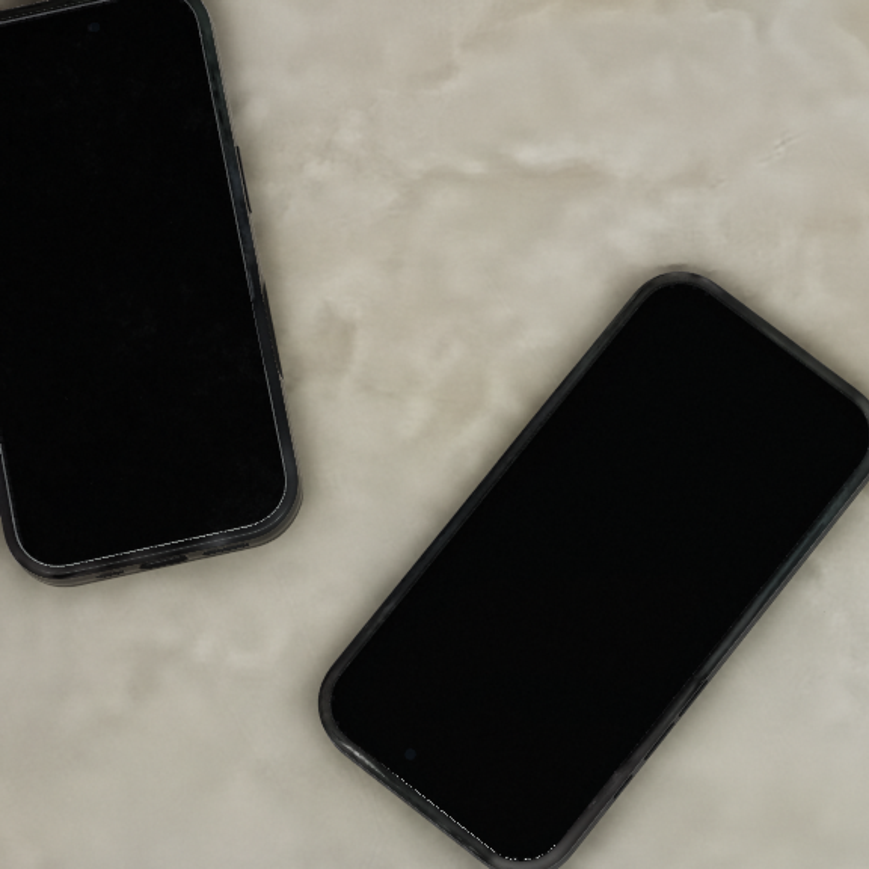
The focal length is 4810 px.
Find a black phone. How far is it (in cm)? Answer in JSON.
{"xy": [506, 723], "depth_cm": 119.8}
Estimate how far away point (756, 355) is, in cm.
121.9
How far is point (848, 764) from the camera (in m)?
1.205
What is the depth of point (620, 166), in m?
1.245
